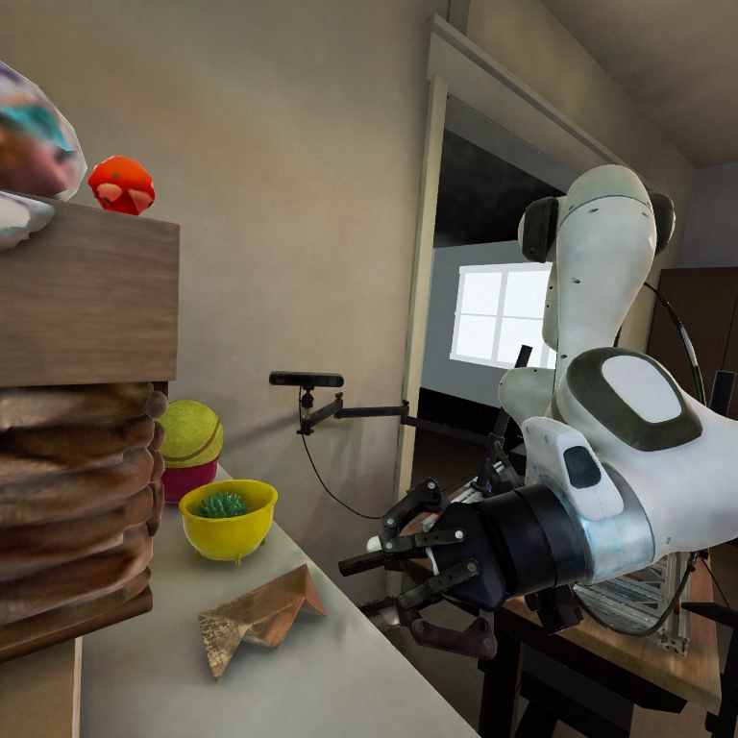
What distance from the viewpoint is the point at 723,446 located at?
0.31 metres

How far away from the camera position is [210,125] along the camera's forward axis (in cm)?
92.4

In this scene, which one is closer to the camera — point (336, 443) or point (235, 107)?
point (235, 107)

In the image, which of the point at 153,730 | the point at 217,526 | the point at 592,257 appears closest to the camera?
the point at 153,730

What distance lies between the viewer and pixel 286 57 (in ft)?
3.30

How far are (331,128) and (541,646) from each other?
130.7 centimetres

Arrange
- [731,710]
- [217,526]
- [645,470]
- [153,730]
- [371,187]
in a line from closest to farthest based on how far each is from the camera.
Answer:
[153,730] → [217,526] → [645,470] → [731,710] → [371,187]

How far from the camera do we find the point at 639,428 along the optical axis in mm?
314

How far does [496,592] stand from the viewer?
0.30 metres

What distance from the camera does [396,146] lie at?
125.2cm

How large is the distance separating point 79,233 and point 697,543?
406mm

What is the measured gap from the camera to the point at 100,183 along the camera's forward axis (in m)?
0.11

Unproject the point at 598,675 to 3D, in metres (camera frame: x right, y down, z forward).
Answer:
(0.389, 0.519, 0.678)

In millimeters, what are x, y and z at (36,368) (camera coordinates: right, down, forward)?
(-81, 0, 97)

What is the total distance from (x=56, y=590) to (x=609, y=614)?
2.896 ft

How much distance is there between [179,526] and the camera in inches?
11.57

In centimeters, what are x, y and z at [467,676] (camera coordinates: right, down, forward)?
(34.7, 108.6, 140.9)

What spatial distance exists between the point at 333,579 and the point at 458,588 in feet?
4.10

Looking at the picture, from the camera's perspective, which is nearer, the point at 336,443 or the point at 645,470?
the point at 645,470

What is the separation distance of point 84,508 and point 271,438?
1.07 m

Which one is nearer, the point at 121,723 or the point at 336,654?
the point at 121,723

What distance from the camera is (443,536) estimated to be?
0.32 metres

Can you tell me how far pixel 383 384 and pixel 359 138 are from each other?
76.4 cm
